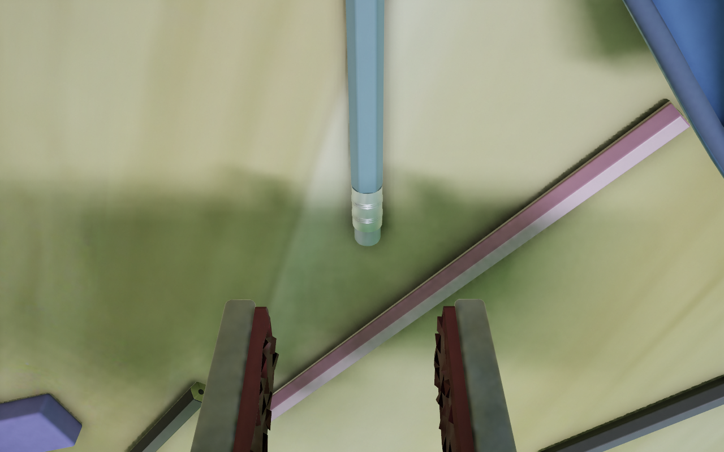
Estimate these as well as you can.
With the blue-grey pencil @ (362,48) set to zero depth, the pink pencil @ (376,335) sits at 5.7 centimeters.
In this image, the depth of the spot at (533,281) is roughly 18.2 centimeters.
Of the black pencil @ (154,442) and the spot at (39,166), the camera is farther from the black pencil @ (154,442).
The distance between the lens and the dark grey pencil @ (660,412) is 21.6 centimeters.
